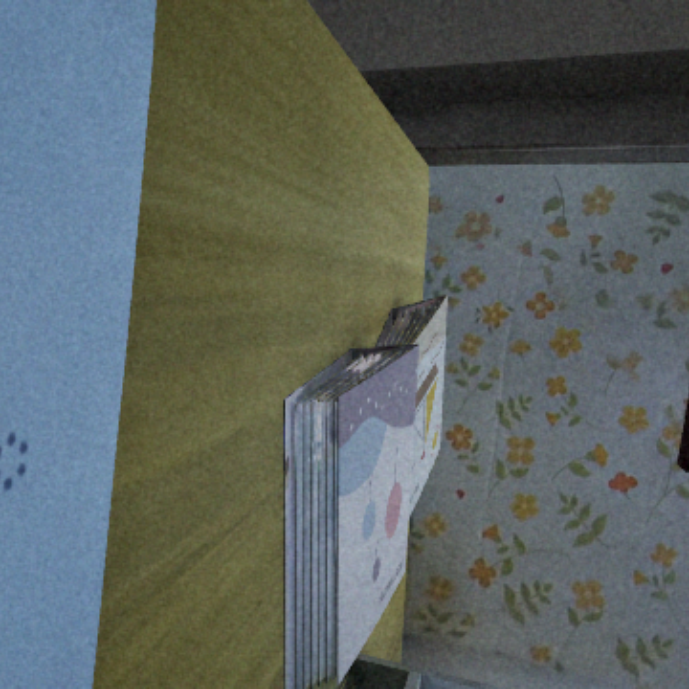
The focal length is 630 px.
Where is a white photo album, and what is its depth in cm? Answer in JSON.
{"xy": [358, 418], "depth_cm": 35.0}
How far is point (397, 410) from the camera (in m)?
0.407
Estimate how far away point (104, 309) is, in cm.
13.8
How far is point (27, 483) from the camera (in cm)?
12.0
